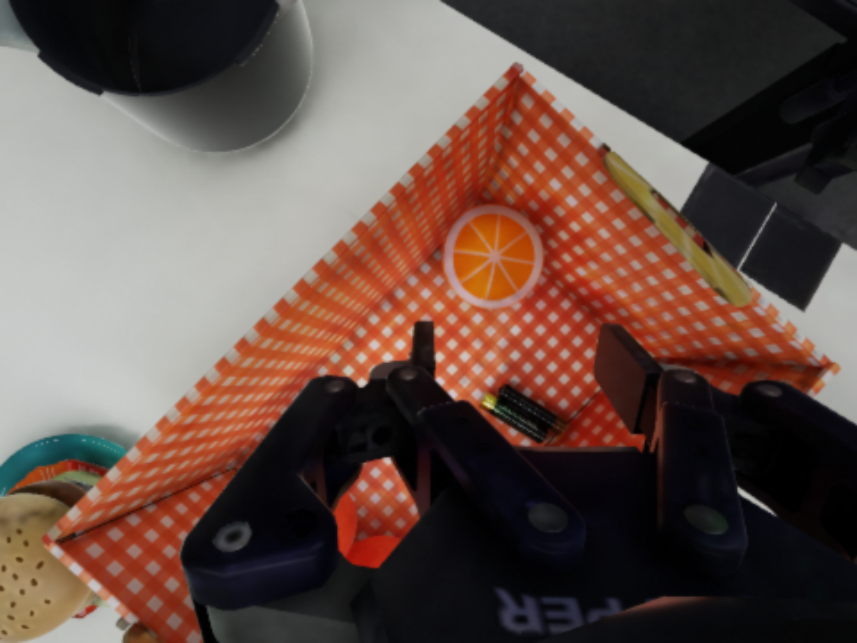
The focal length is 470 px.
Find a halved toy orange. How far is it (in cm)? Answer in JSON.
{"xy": [506, 267], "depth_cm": 24.0}
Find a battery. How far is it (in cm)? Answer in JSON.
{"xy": [545, 418], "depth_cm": 27.4}
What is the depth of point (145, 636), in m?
0.177
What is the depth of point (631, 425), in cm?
14.0
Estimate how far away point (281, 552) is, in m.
0.072
